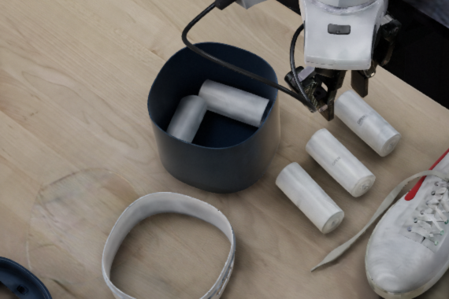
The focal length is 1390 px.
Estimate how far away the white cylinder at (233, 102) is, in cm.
152.9
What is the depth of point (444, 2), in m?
1.693
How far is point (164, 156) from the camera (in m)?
1.510
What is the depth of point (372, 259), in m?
1.437
